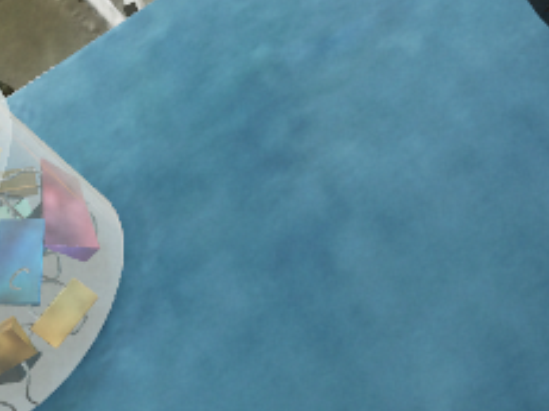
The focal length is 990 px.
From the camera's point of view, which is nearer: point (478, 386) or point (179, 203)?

point (478, 386)

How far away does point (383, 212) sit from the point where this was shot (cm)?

28 cm

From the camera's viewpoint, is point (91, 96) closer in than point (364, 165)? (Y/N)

N

